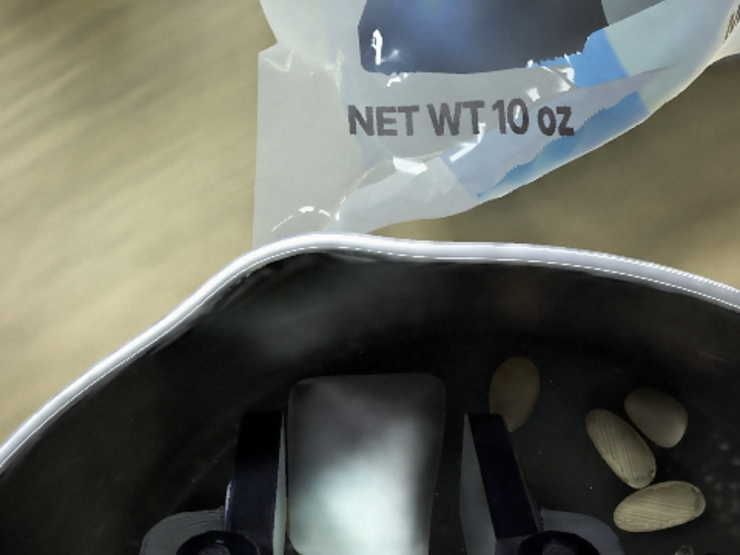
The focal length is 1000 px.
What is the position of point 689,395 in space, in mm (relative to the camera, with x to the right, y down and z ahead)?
(59, 22, 187)

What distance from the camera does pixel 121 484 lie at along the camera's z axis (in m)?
0.17

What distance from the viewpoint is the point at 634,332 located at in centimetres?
16.2

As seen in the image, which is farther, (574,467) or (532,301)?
(574,467)

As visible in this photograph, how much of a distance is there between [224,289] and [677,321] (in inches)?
2.46

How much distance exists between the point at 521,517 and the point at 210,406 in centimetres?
6.2

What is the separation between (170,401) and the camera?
0.16 meters

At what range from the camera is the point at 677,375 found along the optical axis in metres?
0.18

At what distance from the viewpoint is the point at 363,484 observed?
6.47 inches

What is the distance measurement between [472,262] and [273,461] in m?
0.05

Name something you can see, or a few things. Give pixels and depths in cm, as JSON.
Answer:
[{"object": "peanut", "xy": [509, 384], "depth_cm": 18.7}, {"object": "marshmallow", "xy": [386, 466], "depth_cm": 16.4}]

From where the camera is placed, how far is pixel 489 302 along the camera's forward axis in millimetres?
159

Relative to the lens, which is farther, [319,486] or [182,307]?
[319,486]

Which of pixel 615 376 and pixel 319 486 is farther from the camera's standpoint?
pixel 615 376

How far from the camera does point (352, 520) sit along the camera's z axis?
16.5cm

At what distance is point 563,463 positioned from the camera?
19.1cm

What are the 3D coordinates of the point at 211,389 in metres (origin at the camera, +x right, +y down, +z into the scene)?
(-0.027, 0.019, 0.167)
